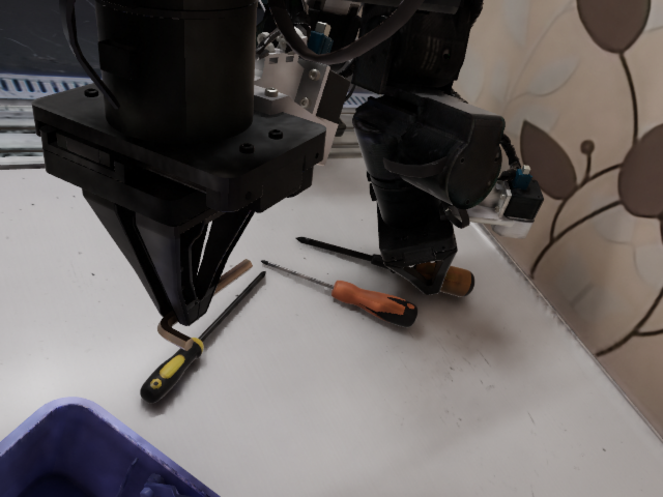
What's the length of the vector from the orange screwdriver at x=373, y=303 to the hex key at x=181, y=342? roughly 31 centimeters
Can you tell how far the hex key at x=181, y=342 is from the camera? roughly 28 centimeters
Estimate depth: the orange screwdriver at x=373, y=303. roughly 58 centimeters
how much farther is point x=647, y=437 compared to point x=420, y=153 roughly 16 centimeters
